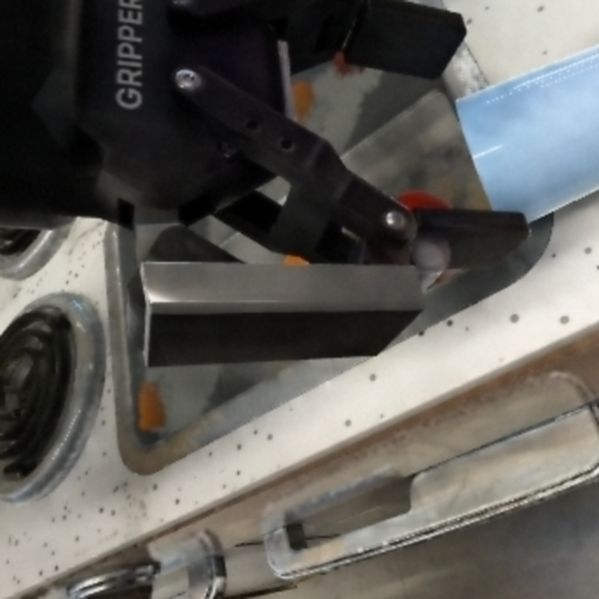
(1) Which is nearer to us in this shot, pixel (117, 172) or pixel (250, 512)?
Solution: pixel (117, 172)
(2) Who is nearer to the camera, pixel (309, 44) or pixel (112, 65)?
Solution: pixel (112, 65)
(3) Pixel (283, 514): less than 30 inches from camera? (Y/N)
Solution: Y
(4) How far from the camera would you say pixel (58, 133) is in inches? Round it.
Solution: 5 inches
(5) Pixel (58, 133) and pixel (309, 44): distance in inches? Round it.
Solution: 4 inches
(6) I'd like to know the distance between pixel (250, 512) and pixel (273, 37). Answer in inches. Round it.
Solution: 9 inches
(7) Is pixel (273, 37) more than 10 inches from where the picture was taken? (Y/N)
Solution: N
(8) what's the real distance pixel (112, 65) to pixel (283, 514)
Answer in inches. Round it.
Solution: 10 inches
